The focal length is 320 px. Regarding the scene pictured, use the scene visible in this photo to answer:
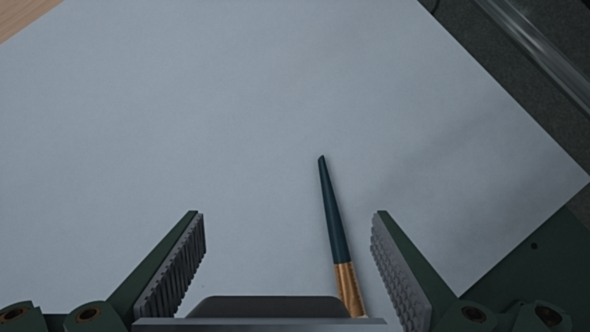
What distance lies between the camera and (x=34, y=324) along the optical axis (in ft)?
0.272

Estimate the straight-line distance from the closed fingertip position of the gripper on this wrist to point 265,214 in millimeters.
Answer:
138

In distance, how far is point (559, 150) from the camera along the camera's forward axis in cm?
31.2

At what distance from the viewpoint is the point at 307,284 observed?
29.9cm

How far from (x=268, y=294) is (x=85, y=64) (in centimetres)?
30.7

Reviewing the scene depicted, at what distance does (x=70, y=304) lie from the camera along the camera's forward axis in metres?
0.303

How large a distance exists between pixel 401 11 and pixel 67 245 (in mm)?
414

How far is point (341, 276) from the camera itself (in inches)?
11.13

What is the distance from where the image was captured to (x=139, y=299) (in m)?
0.100

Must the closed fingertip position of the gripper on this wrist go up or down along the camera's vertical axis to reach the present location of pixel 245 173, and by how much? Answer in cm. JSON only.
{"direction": "up", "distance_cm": 2.3}

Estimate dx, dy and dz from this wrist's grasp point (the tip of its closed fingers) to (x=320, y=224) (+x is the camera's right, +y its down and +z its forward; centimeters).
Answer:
(2.8, 2.6, 13.1)

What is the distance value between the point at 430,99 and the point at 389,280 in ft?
0.807

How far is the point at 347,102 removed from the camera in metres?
0.328

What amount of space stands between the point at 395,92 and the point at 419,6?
102mm

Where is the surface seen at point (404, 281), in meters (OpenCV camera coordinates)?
(0.038, 0.040, 0.112)

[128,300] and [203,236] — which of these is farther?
[203,236]

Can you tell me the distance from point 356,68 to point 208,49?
0.158m

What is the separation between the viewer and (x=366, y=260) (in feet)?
0.987

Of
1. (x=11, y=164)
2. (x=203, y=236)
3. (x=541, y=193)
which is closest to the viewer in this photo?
(x=203, y=236)

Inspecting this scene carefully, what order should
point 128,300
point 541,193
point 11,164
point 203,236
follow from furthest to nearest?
point 11,164
point 541,193
point 203,236
point 128,300

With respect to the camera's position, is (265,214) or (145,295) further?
(265,214)

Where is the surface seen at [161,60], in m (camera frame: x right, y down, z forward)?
(-0.143, -0.113, 0.344)

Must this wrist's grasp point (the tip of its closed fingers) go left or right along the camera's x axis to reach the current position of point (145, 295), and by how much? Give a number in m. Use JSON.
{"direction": "left", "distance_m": 0.044}

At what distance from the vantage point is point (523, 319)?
8.5 centimetres

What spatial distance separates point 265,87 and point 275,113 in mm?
31

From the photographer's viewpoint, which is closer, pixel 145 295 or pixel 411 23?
pixel 145 295

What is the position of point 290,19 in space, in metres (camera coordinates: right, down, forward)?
(-0.005, -0.158, 0.347)
